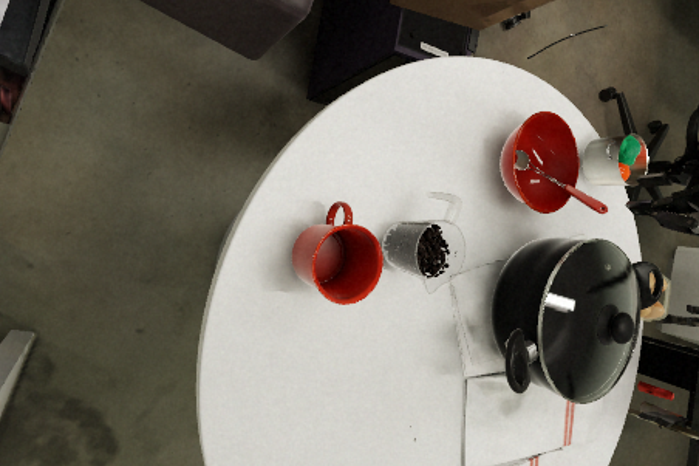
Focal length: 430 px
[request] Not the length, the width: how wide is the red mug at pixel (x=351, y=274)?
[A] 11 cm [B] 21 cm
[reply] [A] 11 cm
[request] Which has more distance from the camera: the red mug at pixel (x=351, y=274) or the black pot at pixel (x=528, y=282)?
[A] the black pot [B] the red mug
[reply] [A] the black pot
